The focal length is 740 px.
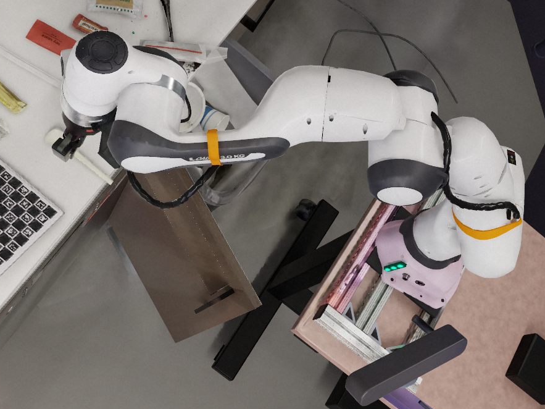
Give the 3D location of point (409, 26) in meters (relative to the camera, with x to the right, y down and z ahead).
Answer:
(0.536, -0.696, 2.880)

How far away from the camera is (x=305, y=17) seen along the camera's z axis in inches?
106.98

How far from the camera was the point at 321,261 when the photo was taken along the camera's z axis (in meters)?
1.895

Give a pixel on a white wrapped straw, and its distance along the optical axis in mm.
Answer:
(10,55), 1390 mm

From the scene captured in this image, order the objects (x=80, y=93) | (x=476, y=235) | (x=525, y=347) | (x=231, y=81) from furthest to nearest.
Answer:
(x=231, y=81), (x=525, y=347), (x=476, y=235), (x=80, y=93)

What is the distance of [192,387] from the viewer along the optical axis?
7.235ft

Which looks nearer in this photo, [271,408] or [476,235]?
[476,235]

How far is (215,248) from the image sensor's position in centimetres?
151.6

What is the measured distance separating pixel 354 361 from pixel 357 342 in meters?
0.052

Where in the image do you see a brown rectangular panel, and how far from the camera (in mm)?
(191, 293), 1781 mm

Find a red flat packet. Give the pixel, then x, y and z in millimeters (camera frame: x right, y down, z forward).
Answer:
(39, 29), at (-453, -339, 1428)

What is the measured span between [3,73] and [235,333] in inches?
42.58

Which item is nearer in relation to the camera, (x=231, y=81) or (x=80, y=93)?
(x=80, y=93)

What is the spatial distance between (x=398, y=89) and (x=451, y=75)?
1.917m

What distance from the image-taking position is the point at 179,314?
1949 millimetres

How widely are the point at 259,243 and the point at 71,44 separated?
43.98 inches

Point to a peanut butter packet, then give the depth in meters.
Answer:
[131,6], 1.505 meters

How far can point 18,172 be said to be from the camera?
4.403 feet

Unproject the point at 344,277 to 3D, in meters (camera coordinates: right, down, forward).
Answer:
(0.156, 0.160, 1.610)

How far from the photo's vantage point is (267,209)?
245.0 centimetres

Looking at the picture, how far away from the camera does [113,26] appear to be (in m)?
1.488
